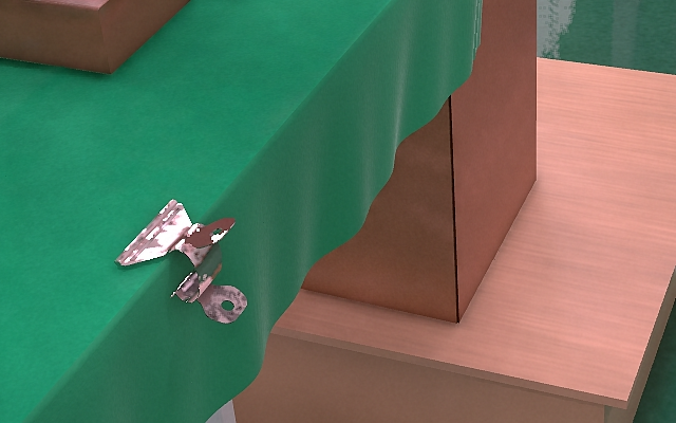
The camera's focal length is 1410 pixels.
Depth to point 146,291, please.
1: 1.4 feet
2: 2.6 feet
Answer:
2
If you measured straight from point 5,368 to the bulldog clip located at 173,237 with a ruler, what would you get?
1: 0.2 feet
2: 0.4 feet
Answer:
2
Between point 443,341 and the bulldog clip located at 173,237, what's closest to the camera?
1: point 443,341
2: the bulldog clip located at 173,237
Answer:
2
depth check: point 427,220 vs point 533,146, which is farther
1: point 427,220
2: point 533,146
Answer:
2
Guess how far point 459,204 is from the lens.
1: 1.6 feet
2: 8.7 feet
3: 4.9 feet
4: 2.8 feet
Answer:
3
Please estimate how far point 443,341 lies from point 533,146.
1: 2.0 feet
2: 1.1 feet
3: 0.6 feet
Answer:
2
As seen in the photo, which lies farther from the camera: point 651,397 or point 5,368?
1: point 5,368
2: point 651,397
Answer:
2
